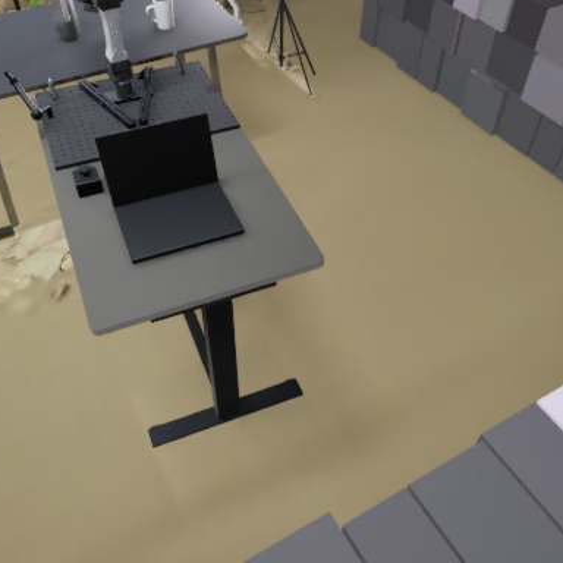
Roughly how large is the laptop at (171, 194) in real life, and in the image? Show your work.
Real span ≈ 38.6 cm
Opposite edges: (152, 124), (187, 248)
Span in the image = sqrt((187 - 152)^2 + (248 - 124)^2) = 129 px
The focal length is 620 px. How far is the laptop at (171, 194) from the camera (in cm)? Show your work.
Depth = focal length * real span / span in the image = 620 * 38.6 / 129 = 185.5 cm
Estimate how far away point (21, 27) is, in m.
2.72
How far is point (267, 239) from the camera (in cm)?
185.1
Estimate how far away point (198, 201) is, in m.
1.94
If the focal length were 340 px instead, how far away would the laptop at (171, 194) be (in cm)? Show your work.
Depth = focal length * real span / span in the image = 340 * 38.6 / 129 = 101.7 cm
